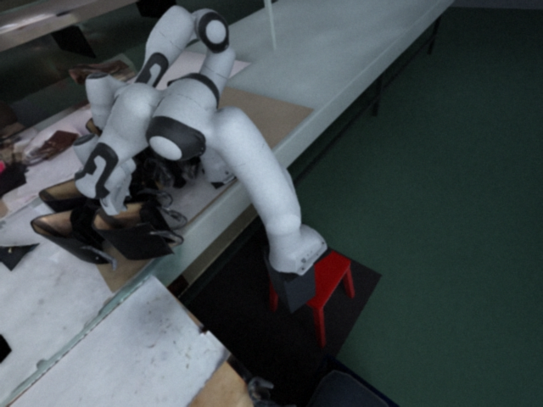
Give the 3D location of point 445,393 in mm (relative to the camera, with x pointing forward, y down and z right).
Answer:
(1310, 901, 829)

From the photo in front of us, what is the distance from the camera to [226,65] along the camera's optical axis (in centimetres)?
104.4

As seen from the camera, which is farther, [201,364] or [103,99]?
[103,99]

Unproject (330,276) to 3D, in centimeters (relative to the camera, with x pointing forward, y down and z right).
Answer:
(131.1, 34.9, 28.0)

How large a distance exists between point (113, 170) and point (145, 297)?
21.75 inches

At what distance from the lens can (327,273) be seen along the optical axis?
4.345 ft

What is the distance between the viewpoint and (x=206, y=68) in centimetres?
104.3

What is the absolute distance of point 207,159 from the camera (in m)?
1.276

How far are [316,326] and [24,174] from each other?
6.353ft

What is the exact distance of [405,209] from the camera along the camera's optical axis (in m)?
2.040

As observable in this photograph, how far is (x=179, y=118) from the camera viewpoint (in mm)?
542

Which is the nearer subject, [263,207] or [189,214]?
[263,207]

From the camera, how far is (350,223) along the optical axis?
202.8cm

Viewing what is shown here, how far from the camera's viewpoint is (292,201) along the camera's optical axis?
711mm

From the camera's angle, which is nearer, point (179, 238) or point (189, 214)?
point (179, 238)

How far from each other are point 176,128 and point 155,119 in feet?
0.154

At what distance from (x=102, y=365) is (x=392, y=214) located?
1882 millimetres
